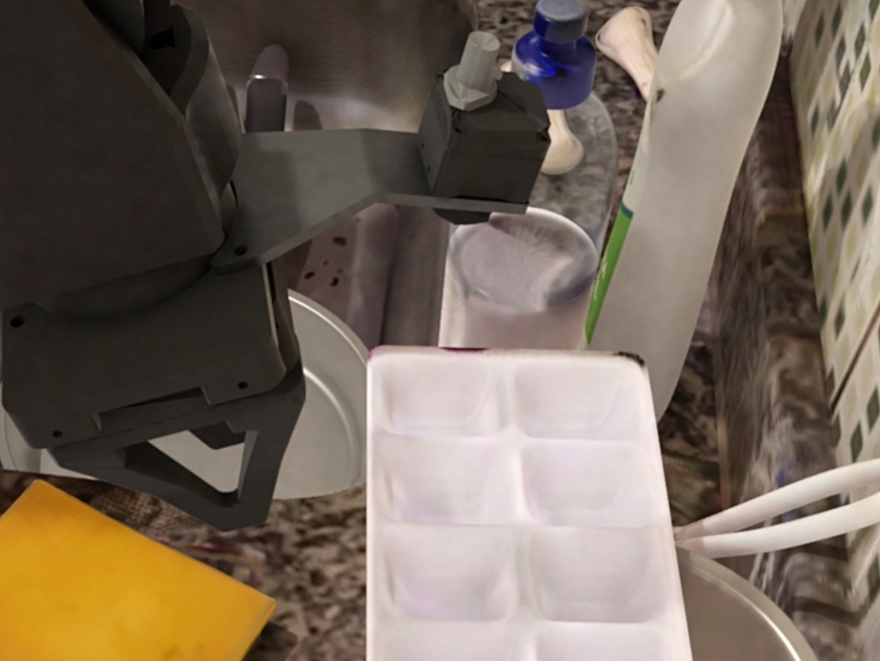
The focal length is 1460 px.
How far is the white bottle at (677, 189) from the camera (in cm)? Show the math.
True span ≈ 3.9 cm
Edge pixels: (629, 175), (728, 205)
Span in pixels = √((728 − 629)² + (205 − 175)²) = 103 px
Depth = focal length × true span / span in pixels = 1460 × 3.9 / 103 = 55.3 cm
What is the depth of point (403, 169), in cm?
35.5
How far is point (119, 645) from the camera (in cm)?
54.7
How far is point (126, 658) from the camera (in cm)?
54.4
